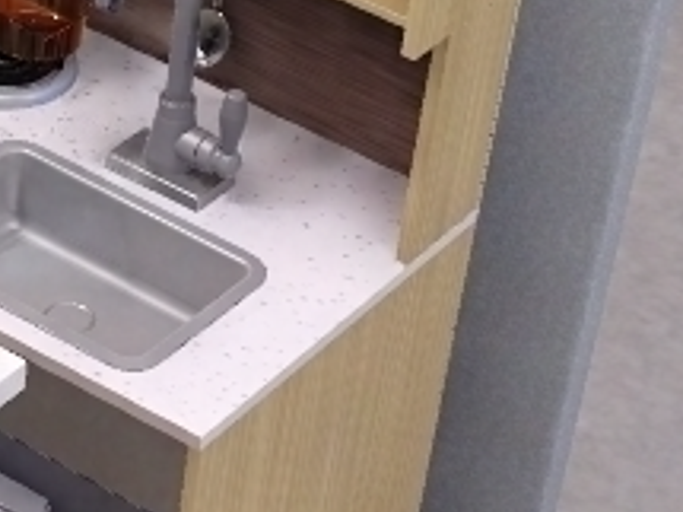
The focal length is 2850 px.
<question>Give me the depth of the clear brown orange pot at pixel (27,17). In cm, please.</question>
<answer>Approx. 239 centimeters.</answer>
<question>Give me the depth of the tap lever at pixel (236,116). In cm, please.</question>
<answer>Approx. 219 centimeters.</answer>
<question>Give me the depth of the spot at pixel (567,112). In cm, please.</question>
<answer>Approx. 230 centimeters.</answer>
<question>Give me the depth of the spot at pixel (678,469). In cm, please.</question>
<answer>Approx. 302 centimeters.</answer>
